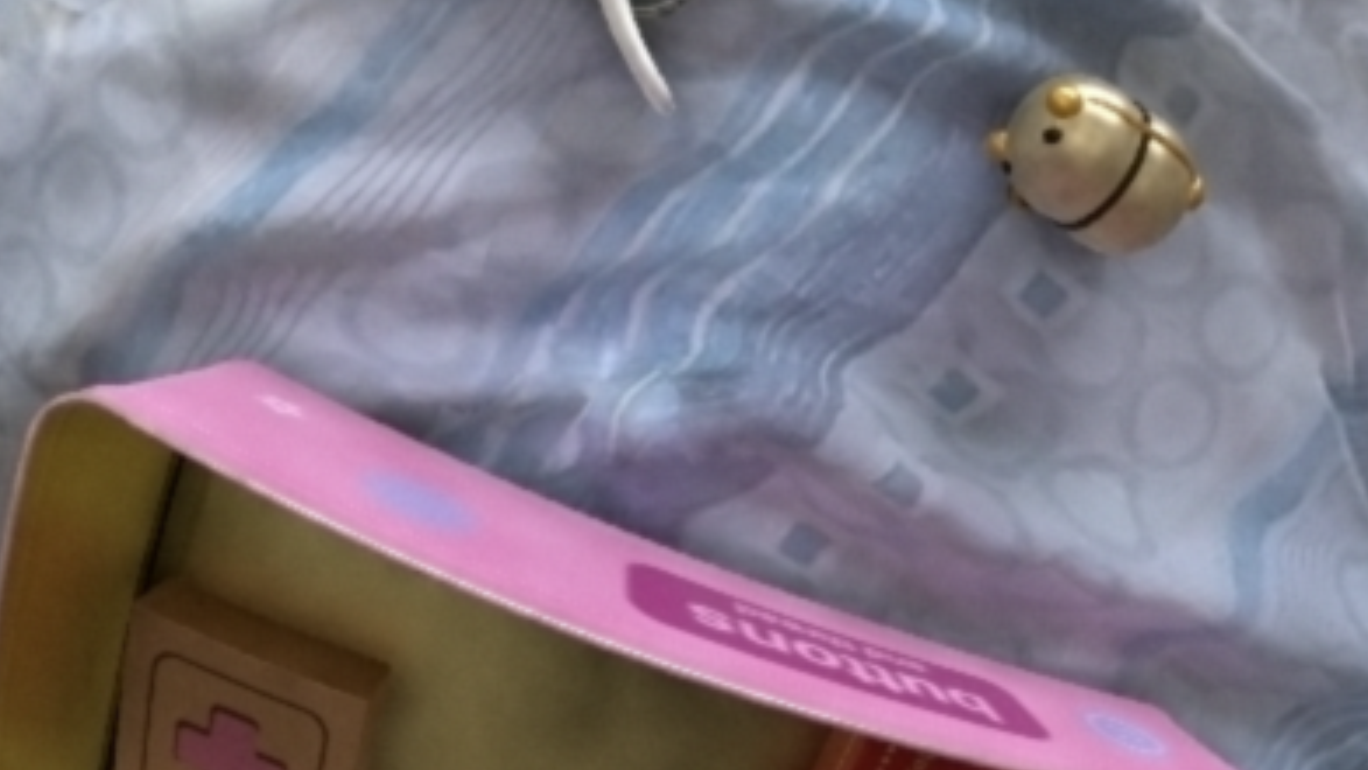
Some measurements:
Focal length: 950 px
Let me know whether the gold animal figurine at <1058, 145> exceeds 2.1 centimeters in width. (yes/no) Yes.
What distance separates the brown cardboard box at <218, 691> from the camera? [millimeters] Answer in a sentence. From the viewpoint of this photo, the brown cardboard box at <218, 691> is 166 millimeters away.
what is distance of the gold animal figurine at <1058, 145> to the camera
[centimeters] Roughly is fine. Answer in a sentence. The distance from the camera to the gold animal figurine at <1058, 145> is 19 centimeters.
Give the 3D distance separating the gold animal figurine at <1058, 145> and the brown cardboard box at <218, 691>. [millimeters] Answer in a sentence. The direct distance between the gold animal figurine at <1058, 145> and the brown cardboard box at <218, 691> works out to 218 millimeters.
